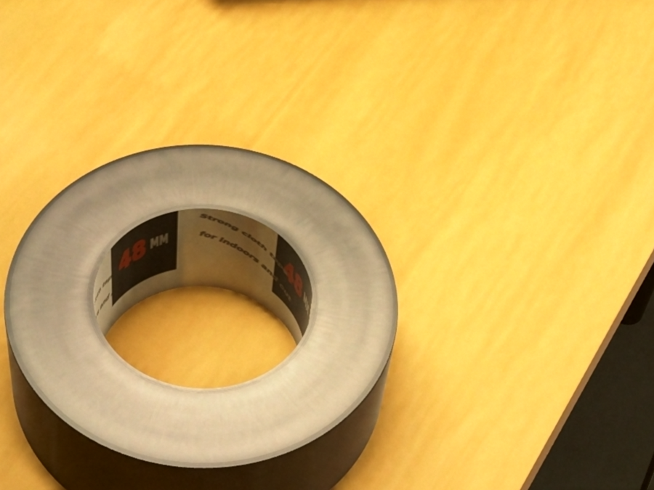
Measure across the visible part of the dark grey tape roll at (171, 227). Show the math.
Actual size ≈ 12.5 cm
Opposite edges: (4, 317), (398, 317)
Apparent size = 398 - 4 = 394 px
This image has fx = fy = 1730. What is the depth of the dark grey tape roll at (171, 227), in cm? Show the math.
Depth = focal length × actual size / apparent size = 1730 × 12.5 / 394 = 54.9 cm
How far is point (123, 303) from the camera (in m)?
0.597
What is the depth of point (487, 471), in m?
0.580
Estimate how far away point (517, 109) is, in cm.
68.0
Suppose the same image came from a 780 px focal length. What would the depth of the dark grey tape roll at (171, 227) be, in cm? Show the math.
Depth = focal length × actual size / apparent size = 780 × 12.5 / 394 = 24.7 cm
